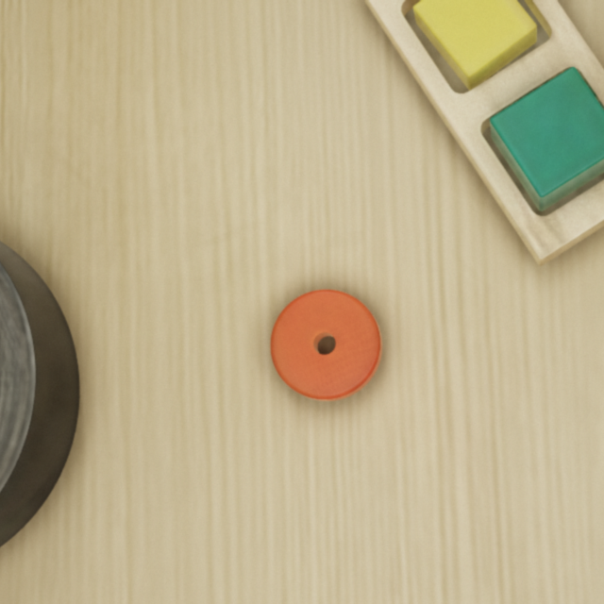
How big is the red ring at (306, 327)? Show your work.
Real span: about 3.8 cm
Edges: (269, 345), (382, 345)
Span in the image = 382 - 269 = 113 px
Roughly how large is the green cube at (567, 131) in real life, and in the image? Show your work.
Real span: about 3.7 cm
Edges: (511, 167), (603, 109)
Span in the image = sqrt((603 - 511)^2 + (167 - 109)^2) = 109 px
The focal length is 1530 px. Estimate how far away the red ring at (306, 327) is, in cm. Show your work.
Depth = focal length * real span / span in the image = 1530 * 3.8 / 113 = 51.5 cm
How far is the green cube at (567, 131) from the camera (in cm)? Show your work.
Depth = focal length * real span / span in the image = 1530 * 3.7 / 109 = 51.9 cm
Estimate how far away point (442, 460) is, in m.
0.516
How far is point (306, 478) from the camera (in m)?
0.517
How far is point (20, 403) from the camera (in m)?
0.477
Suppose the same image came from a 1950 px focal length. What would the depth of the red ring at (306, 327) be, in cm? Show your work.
Depth = focal length * real span / span in the image = 1950 * 3.8 / 113 = 65.6 cm
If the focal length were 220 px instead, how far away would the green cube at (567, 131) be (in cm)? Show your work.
Depth = focal length * real span / span in the image = 220 * 3.7 / 109 = 7.5 cm
